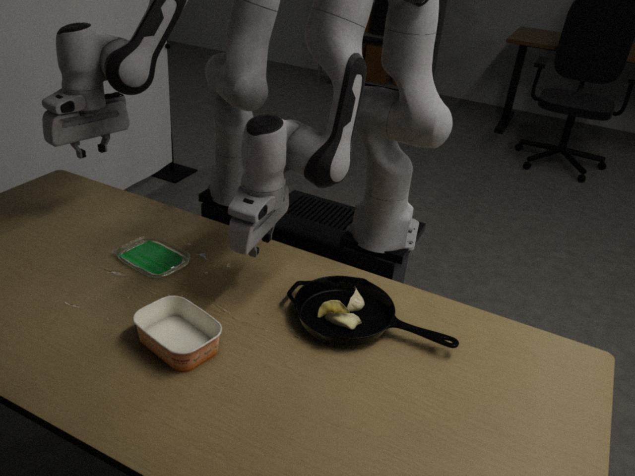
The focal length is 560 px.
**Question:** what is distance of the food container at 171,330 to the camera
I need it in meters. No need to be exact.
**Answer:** That's 1.11 meters.

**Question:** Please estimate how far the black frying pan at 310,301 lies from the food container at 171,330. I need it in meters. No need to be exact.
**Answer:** Around 0.30 meters, point to point.

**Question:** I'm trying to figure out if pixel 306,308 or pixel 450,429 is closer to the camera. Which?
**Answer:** Pretty sure it's pixel 450,429.

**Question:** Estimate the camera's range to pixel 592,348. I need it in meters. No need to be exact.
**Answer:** About 1.18 meters.

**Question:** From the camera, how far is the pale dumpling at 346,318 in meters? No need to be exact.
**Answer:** Depth: 1.15 meters.

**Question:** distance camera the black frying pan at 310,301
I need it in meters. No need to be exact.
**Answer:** I'd say 1.24 meters.

